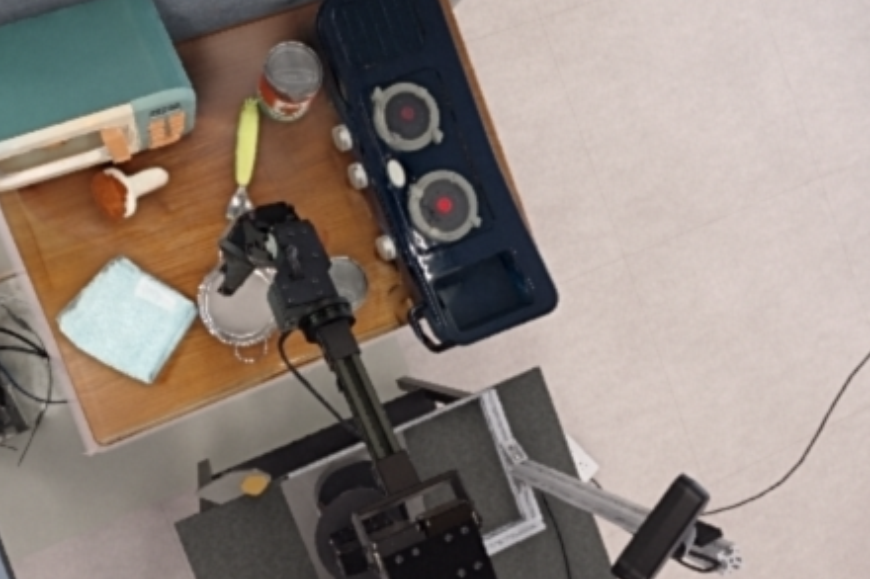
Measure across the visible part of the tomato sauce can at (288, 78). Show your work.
Physical span ≈ 9.4 cm
Opposite edges: (270, 116), (305, 45)
Span in pixels = √((305 − 270)² + (116 − 45)²) = 79 px
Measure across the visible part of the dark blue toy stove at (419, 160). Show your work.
Physical span ≈ 17.6 cm
Opposite edges: (354, 187), (488, 133)
Span in pixels = √((488 − 354)² + (187 − 133)²) = 144 px
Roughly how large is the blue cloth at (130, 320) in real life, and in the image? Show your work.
Physical span ≈ 12.0 cm
Opposite edges: (83, 289), (173, 349)
Span in pixels = √((173 − 83)² + (349 − 289)²) = 108 px
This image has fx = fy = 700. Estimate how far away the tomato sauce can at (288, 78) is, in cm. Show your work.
Depth = focal length × physical span ÷ span in pixels = 700 × 9.4 ÷ 79 = 83.3 cm
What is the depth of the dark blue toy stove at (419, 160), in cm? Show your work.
Depth = focal length × physical span ÷ span in pixels = 700 × 17.6 ÷ 144 = 85.6 cm
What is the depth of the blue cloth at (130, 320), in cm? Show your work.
Depth = focal length × physical span ÷ span in pixels = 700 × 12.0 ÷ 108 = 77.8 cm
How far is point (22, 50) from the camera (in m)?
0.65
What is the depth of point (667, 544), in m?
0.51
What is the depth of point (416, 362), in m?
1.58
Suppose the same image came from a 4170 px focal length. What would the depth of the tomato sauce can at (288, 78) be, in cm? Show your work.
Depth = focal length × physical span ÷ span in pixels = 4170 × 9.4 ÷ 79 = 496.2 cm
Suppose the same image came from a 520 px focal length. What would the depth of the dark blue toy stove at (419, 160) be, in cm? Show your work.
Depth = focal length × physical span ÷ span in pixels = 520 × 17.6 ÷ 144 = 63.6 cm
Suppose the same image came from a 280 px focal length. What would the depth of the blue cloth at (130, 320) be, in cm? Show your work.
Depth = focal length × physical span ÷ span in pixels = 280 × 12.0 ÷ 108 = 31.1 cm
